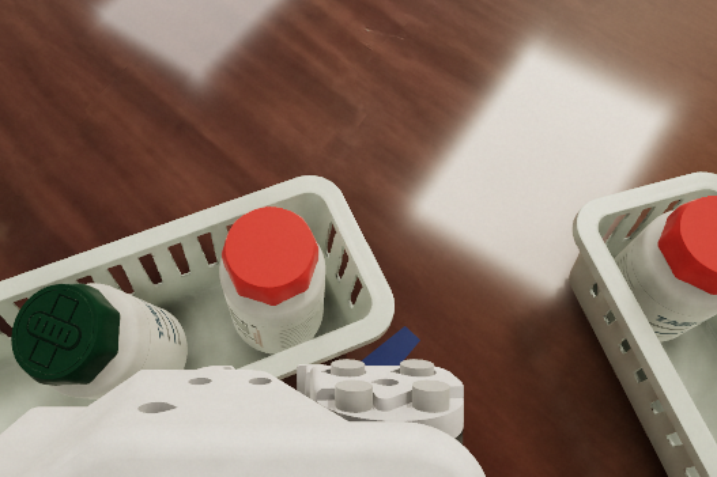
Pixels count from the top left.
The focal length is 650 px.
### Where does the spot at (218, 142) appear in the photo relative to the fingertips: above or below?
Above

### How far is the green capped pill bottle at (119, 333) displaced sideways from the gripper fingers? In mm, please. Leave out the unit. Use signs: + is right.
-68

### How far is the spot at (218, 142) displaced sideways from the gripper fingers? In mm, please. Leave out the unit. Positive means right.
-46

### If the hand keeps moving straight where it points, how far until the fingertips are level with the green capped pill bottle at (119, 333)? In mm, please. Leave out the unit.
79

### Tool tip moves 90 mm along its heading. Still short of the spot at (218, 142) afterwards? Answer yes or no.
Yes

